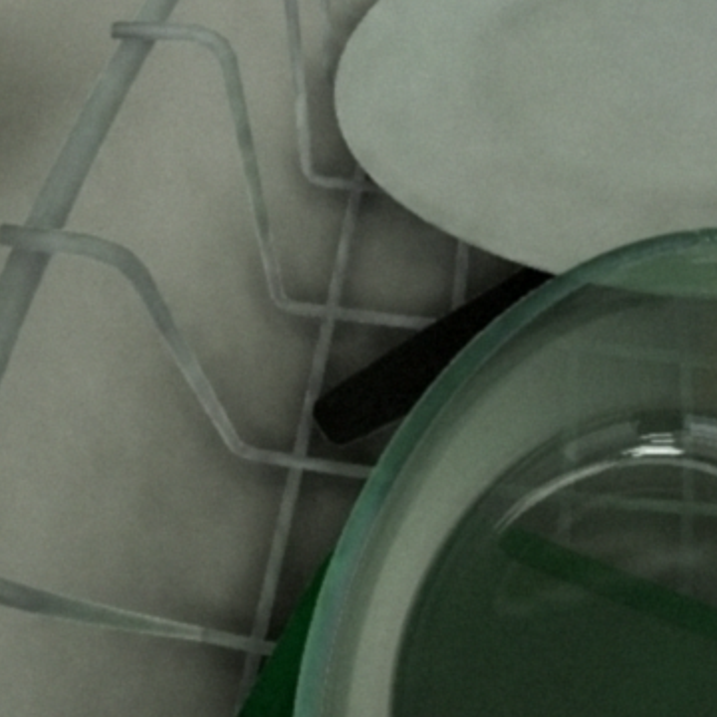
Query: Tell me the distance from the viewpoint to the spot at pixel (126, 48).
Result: 9.7 centimetres
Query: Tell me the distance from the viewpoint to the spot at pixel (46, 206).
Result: 8.3 centimetres
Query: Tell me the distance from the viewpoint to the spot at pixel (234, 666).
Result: 14.5 centimetres
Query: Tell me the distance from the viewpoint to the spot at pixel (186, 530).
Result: 15.9 centimetres
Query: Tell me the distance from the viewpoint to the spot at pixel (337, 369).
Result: 17.8 centimetres
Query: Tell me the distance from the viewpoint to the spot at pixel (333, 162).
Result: 20.9 centimetres
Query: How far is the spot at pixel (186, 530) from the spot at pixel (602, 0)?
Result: 23.3 centimetres
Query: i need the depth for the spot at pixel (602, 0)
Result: 21.1 centimetres
